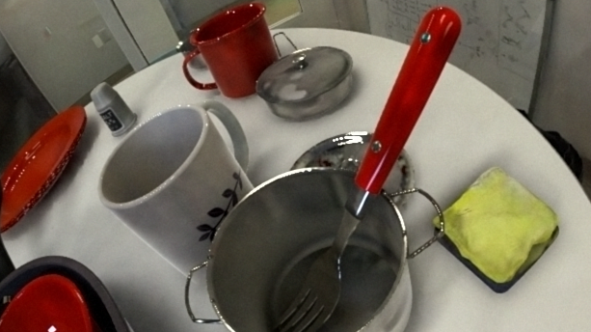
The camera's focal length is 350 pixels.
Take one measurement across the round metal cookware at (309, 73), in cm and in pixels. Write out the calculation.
Real size ≈ 9.6 cm
Endpoints: (257, 91), (351, 59)
Apparent size = √((351 − 257)² + (91 − 59)²) = 99 px
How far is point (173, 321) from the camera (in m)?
0.211
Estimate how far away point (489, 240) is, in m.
0.180
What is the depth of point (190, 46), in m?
0.481
